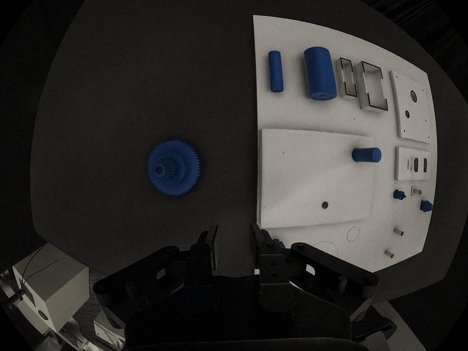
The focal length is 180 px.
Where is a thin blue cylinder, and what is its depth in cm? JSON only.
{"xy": [276, 66], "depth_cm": 17.3}
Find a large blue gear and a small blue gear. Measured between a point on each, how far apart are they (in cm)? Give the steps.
Large blue gear: at (180, 151), depth ≈ 19.1 cm
Small blue gear: at (172, 173), depth ≈ 17.2 cm
Difference in the image plane ≈ 2.4 cm
Depth difference = 19.1 − 17.2 = 1.9 cm
Straight-line distance = √(difference in the image plane² + depth difference²) = √(2.4² + 1.9²) = 3.1 cm
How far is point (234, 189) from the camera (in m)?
0.206
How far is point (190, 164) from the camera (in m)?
0.193
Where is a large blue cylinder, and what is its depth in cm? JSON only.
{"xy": [316, 59], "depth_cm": 15.8}
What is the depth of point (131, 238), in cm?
21.0
